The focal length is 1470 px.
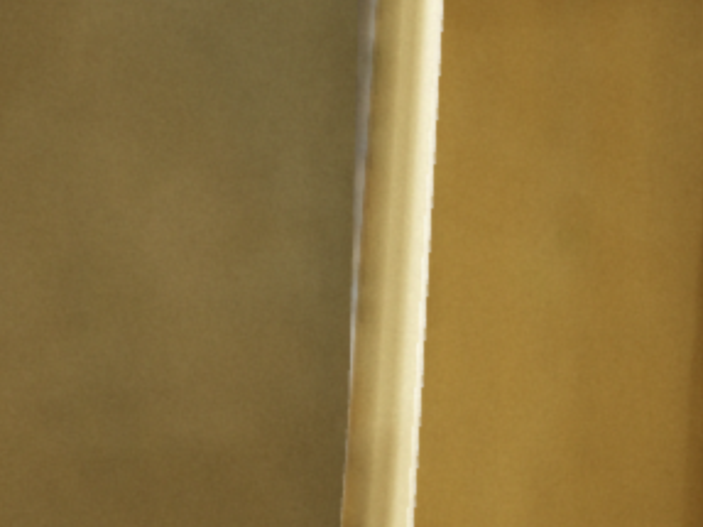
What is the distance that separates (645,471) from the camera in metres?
0.45

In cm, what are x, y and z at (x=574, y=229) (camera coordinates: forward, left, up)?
(48.0, -7.2, 1.1)

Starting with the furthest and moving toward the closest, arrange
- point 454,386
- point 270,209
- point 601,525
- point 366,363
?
1. point 454,386
2. point 601,525
3. point 270,209
4. point 366,363

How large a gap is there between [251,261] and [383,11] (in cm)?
14.9

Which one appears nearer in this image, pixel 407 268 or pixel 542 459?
pixel 407 268

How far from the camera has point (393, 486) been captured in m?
0.08

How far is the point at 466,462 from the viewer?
0.48 m

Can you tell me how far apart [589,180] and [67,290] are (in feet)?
0.89

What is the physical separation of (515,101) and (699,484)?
5.53 inches

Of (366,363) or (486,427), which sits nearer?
(366,363)

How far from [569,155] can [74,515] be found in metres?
0.29

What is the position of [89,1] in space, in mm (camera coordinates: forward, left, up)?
(251, 45, 45)

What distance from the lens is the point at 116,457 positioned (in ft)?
0.76

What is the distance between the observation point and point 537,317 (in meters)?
0.48

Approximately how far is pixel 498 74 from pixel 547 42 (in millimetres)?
20

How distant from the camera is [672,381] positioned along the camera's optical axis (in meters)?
0.46

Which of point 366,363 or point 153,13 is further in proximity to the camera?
point 153,13

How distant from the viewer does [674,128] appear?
1.551 feet

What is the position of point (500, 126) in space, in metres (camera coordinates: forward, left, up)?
(0.498, -0.050, 0.046)

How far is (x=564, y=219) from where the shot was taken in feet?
1.58

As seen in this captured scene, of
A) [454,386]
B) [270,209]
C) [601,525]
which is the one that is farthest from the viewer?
[454,386]

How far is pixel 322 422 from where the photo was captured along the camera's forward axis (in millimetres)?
219
